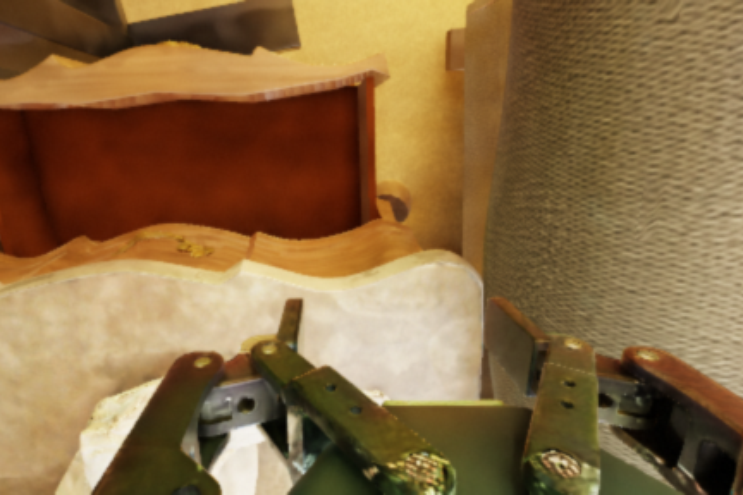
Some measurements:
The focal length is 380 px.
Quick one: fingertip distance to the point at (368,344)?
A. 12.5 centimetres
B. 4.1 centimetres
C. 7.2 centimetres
A
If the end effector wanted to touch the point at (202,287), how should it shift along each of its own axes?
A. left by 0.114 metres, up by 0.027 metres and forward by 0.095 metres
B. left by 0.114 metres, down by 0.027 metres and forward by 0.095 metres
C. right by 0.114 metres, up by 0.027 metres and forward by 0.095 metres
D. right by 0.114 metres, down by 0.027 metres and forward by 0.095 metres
B
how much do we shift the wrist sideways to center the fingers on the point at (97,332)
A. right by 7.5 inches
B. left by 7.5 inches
B
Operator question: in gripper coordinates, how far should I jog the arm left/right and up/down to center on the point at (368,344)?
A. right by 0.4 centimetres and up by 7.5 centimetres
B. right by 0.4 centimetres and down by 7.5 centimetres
B
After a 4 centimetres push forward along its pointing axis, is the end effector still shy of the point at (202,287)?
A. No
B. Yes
B
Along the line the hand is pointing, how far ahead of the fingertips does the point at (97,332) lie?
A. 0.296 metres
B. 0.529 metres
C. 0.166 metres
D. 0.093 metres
D
